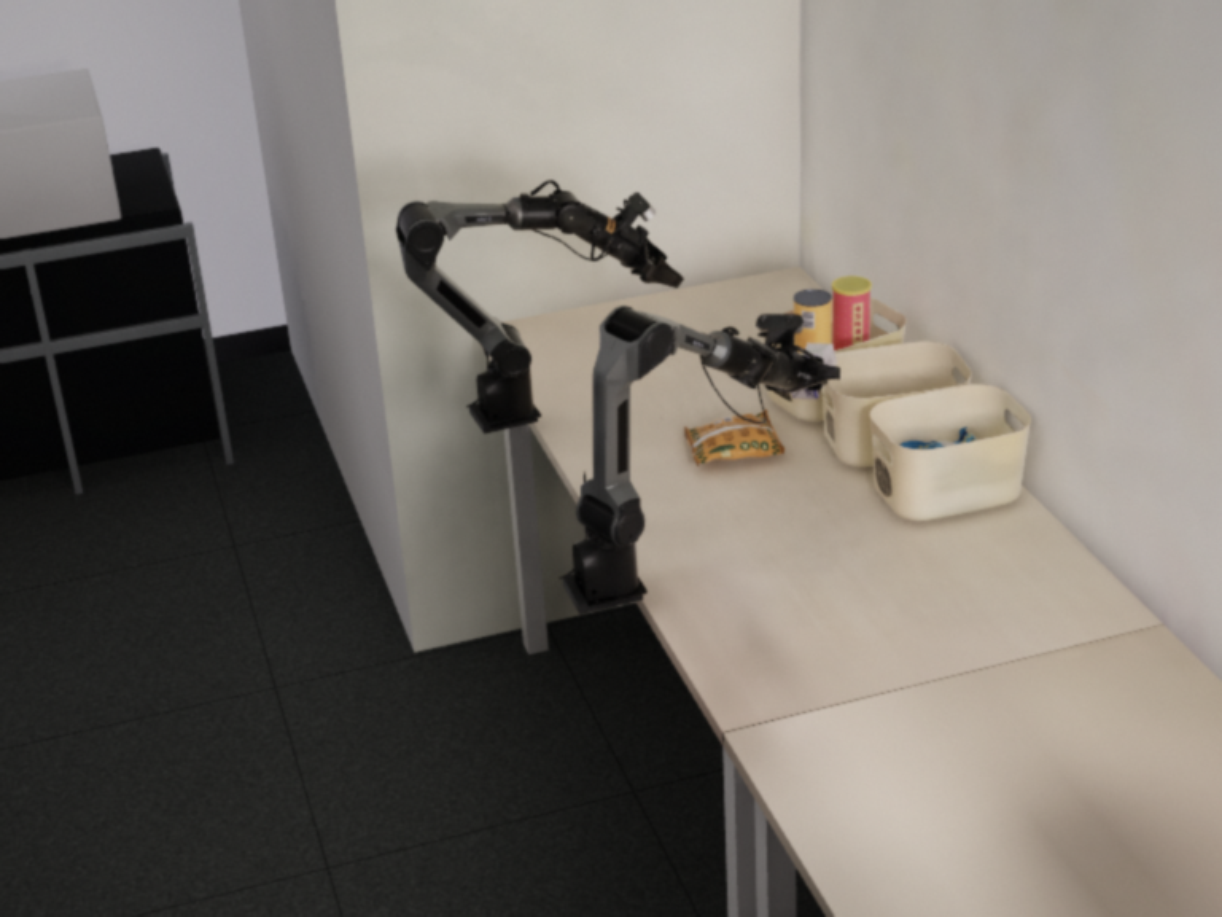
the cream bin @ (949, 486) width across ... 0.25 metres
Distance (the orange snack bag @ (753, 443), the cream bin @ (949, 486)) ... 0.37 metres
